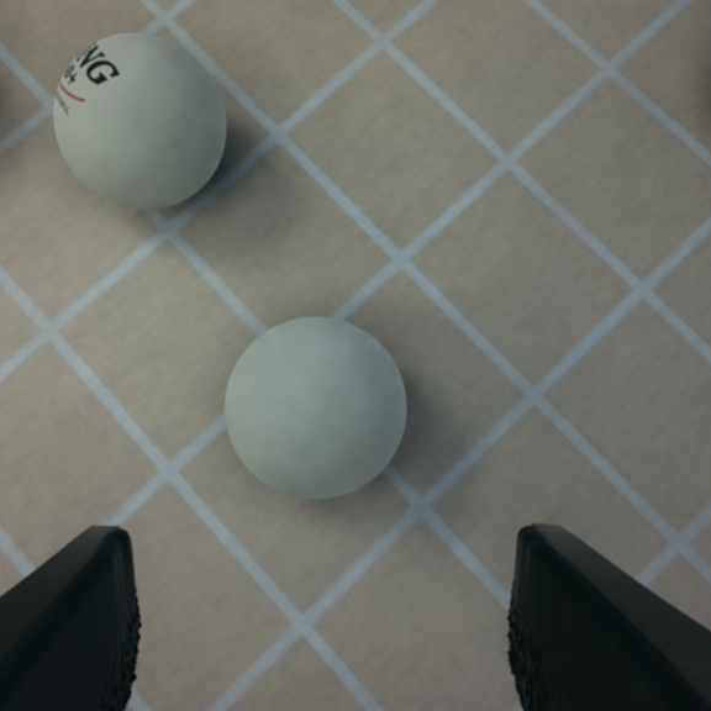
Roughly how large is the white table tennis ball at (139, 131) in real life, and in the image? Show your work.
True span: about 3.8 cm
Edges: (139, 33), (139, 208)
Span in the image = 208 - 33 = 175 px
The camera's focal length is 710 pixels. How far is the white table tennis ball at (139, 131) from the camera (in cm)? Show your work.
Depth = focal length * true span / span in the image = 710 * 3.8 / 175 = 15.4 cm
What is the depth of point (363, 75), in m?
0.20
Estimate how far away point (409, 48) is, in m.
0.20
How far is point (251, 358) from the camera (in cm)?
14.7
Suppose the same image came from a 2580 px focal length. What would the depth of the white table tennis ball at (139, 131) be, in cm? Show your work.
Depth = focal length * true span / span in the image = 2580 * 3.8 / 175 = 56.0 cm
